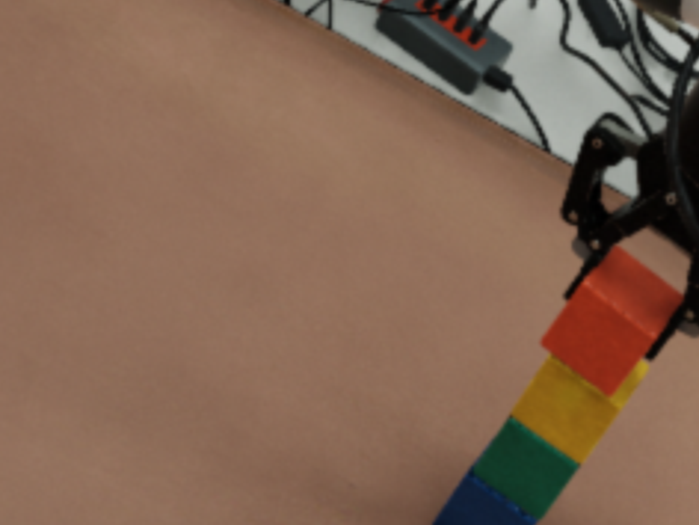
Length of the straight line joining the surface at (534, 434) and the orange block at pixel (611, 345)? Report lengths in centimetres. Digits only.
9

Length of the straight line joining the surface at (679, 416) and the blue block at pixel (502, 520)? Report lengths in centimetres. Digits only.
24

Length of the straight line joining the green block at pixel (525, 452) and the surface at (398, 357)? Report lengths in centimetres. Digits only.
17

